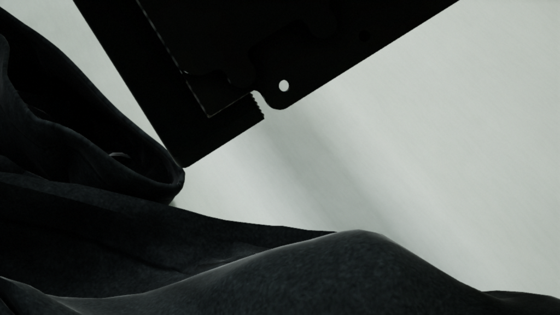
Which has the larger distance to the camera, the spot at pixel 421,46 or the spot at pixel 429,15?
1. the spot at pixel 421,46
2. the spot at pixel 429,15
1
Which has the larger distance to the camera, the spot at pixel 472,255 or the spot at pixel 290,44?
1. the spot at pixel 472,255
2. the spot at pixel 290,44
1
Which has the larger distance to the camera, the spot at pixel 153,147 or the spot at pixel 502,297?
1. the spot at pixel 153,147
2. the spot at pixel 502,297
1
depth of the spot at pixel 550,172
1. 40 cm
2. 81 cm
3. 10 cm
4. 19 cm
2
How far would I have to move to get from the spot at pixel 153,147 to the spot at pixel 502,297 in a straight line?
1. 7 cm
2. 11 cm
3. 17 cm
3
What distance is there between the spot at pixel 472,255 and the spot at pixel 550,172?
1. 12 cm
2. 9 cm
2
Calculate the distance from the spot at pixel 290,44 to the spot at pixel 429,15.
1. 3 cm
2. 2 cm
1
